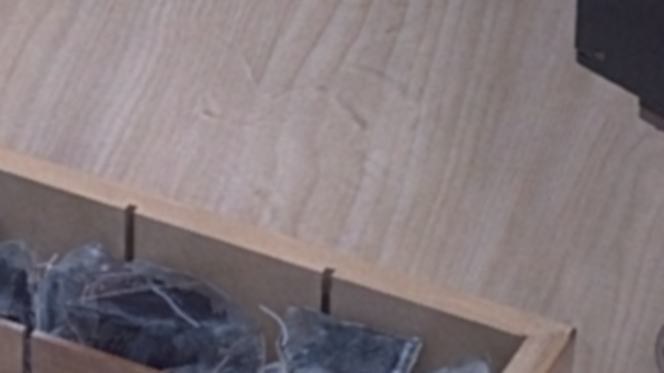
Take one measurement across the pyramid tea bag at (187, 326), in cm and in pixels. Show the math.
Physical size ≈ 5.3 cm
Edge pixels: (83, 292), (245, 346)
Size in pixels = √((245 - 83)² + (346 - 292)²) = 171 px
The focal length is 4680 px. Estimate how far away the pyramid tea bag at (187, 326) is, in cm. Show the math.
Distance from the camera = focal length × physical size / size in pixels = 4680 × 5.3 / 171 = 145.1 cm
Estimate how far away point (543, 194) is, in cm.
161.1
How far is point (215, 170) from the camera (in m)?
1.620
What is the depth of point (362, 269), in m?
1.459
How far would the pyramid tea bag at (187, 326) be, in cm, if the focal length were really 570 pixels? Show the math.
Distance from the camera = focal length × physical size / size in pixels = 570 × 5.3 / 171 = 17.7 cm
